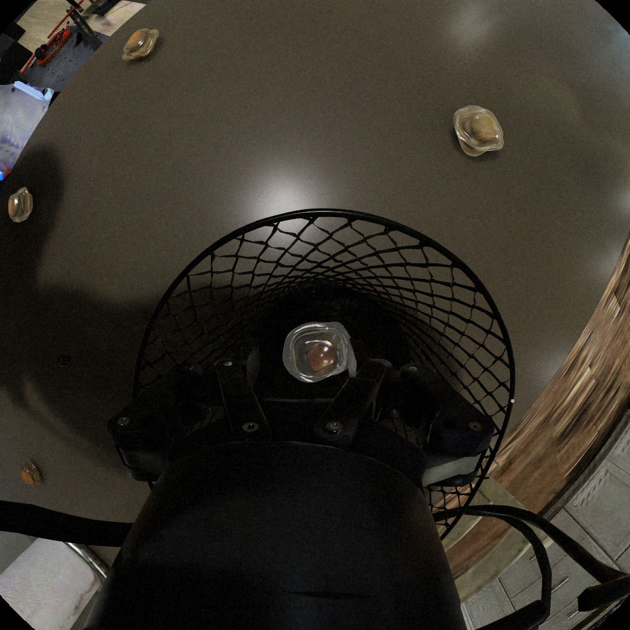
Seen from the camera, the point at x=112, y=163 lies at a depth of 197mm.
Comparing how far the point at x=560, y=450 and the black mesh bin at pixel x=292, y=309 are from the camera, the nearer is the black mesh bin at pixel x=292, y=309.
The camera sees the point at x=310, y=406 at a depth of 105mm.
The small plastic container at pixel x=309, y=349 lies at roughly 177mm from the camera.
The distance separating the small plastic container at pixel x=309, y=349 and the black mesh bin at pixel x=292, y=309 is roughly 38mm.
